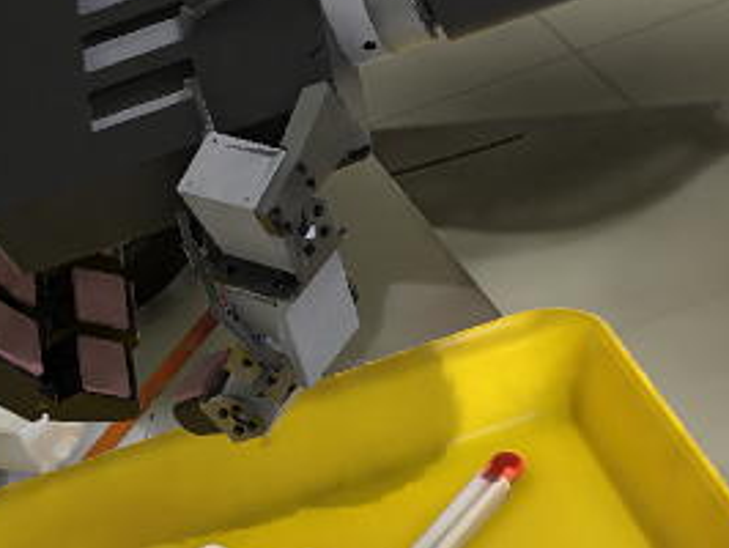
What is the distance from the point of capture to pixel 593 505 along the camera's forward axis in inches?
50.42

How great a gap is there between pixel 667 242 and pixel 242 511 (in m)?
1.658

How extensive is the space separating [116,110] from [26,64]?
0.035 meters

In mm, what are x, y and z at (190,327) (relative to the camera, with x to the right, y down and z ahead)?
(-90, 28, 1505)

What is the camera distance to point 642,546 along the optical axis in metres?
1.246

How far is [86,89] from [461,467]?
415 mm

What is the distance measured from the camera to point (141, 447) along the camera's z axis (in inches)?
52.12

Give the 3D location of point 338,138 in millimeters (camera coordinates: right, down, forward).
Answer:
(-8, -44, 932)

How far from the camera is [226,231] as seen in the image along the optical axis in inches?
36.72

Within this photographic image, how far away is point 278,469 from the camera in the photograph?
4.375 feet

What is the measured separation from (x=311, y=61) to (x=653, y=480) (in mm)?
377

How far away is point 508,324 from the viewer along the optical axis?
4.415 feet

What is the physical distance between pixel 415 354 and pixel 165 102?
0.401m

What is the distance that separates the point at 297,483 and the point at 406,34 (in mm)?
418

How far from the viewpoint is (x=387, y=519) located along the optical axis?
1.308 m

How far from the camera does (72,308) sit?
108.5 cm

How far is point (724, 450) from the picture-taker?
2.601 metres

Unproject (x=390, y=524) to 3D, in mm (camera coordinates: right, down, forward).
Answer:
(12, 112, 1304)
